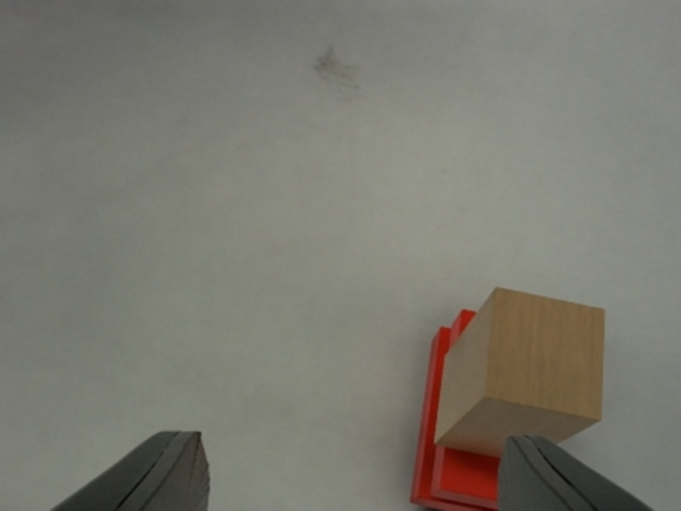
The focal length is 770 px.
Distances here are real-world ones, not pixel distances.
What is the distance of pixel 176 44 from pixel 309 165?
69 mm

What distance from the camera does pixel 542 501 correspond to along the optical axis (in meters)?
0.087

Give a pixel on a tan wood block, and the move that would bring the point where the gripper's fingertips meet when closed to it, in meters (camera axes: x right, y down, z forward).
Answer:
(490, 374), offset (0.030, 0.000, 0.052)

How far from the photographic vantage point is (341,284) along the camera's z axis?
0.247m

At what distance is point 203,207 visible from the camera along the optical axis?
0.833 ft

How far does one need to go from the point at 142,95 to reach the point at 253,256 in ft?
0.239

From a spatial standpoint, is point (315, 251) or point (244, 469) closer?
point (244, 469)

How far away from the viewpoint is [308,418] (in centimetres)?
22.8

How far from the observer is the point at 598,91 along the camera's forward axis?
290 mm

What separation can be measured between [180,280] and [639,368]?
149mm

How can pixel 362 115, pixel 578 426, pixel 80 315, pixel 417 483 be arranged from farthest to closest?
1. pixel 362 115
2. pixel 80 315
3. pixel 417 483
4. pixel 578 426

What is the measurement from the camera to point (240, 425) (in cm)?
22.5

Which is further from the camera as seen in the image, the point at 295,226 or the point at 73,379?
the point at 295,226

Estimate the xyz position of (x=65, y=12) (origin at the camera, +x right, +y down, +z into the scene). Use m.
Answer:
(-0.100, -0.089, 0.282)

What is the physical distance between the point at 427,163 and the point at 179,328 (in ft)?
0.336

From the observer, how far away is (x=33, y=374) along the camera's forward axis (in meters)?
0.226

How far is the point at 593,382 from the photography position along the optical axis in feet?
0.523

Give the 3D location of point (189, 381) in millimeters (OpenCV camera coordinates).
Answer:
(-45, 37, 229)
